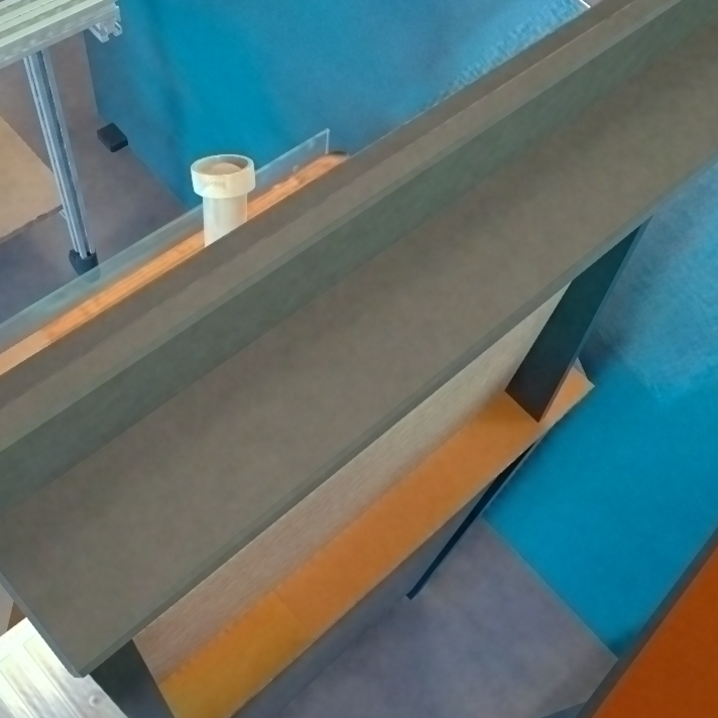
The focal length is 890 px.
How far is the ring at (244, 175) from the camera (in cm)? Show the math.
Real span ≈ 3.9 cm
Edges: (192, 180), (255, 172)
Apparent span = √((255 - 192)² + (180 - 172)²) = 64 px
Distance = focal length · real span / apparent span = 890 · 3.9 / 64 = 54.2 cm
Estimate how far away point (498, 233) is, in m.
0.274
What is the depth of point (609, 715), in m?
0.401
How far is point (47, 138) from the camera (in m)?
1.003
